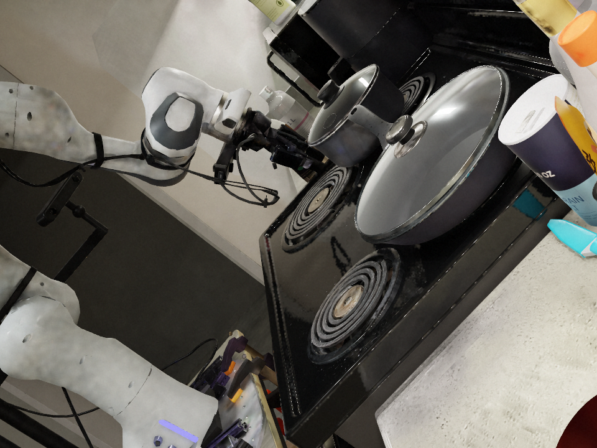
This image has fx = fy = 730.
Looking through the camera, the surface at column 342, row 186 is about 1.33 m away.
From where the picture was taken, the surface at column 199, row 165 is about 2.42 m away.
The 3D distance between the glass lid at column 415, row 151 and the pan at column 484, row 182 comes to 0.11 m.
